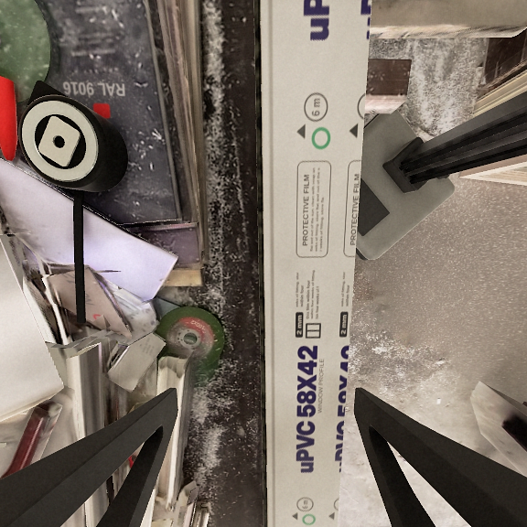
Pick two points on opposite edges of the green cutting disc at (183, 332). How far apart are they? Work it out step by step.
Physical size ≈ 8.5 cm
Edge pixels: (160, 321), (221, 350)
Size in pixels = √((221 − 160)² + (350 − 321)²) = 68 px
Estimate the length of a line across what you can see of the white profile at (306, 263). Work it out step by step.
Physical size ≈ 5.9 cm
Edge pixels: (258, 263), (354, 263)
Size in pixels = 354 − 258 = 96 px
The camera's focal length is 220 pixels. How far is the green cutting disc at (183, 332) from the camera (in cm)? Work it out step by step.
Depth = focal length × physical size ÷ size in pixels = 220 × 8.5 ÷ 68 = 27.5 cm
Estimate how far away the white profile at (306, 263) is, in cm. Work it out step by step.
Depth = focal length × physical size ÷ size in pixels = 220 × 5.9 ÷ 96 = 13.5 cm
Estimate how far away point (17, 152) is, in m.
0.17
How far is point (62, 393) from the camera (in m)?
0.21
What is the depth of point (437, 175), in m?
0.70
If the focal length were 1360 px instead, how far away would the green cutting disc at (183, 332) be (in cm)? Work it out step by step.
Depth = focal length × physical size ÷ size in pixels = 1360 × 8.5 ÷ 68 = 170.0 cm
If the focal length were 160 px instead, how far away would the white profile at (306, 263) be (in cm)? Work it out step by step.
Depth = focal length × physical size ÷ size in pixels = 160 × 5.9 ÷ 96 = 9.8 cm
